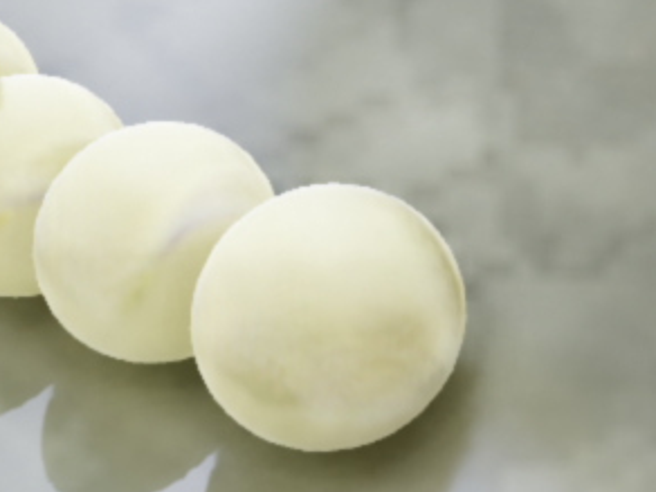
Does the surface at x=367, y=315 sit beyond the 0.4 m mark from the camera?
No.
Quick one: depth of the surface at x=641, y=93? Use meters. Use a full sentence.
Looking through the camera, the surface at x=641, y=93 is about 0.273 m away.
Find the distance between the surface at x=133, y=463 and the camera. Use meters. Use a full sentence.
The depth of the surface at x=133, y=463 is 0.259 m.
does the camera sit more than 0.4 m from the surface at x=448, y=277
No.
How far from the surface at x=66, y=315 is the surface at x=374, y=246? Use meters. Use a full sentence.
A straight line from the surface at x=374, y=246 to the surface at x=66, y=315 would be 0.048 m long.
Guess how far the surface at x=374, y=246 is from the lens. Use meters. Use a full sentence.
From where the picture was taken, the surface at x=374, y=246 is about 0.235 m away.
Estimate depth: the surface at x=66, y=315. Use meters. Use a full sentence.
The photo places the surface at x=66, y=315 at a depth of 0.262 m.
